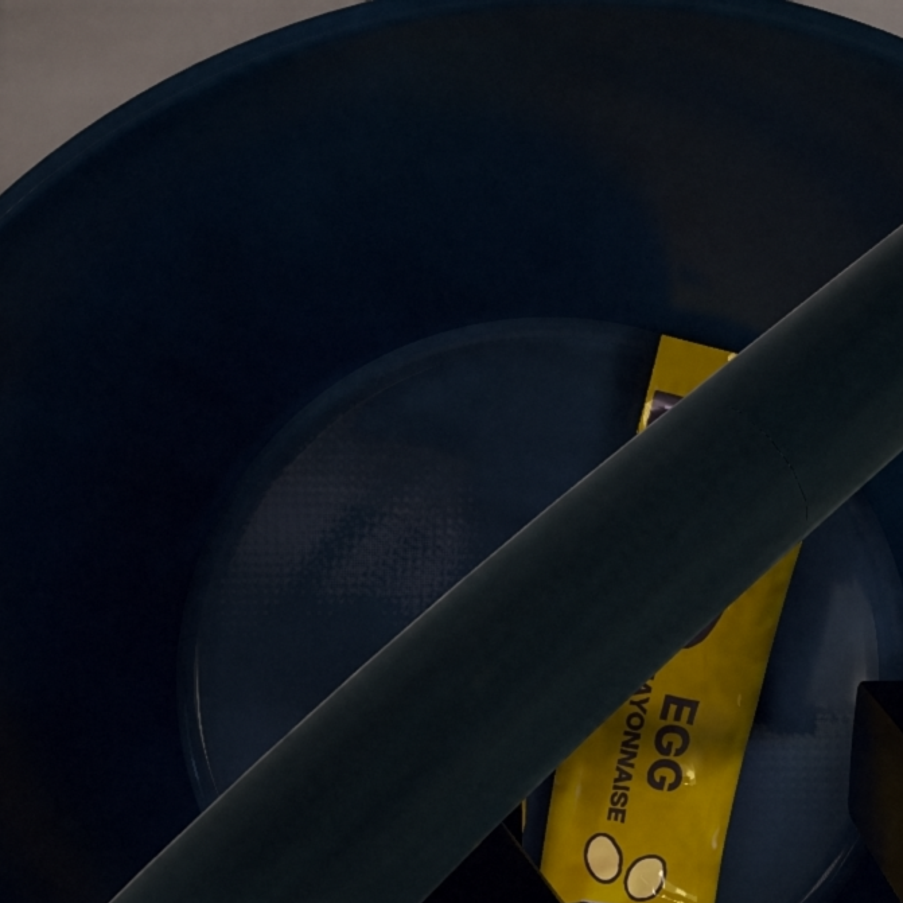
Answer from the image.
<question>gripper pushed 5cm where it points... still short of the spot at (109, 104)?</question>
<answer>No</answer>
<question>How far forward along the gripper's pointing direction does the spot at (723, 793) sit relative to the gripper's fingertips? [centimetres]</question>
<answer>0.8cm</answer>
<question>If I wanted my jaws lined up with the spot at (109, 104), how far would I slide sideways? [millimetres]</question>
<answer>85mm left</answer>
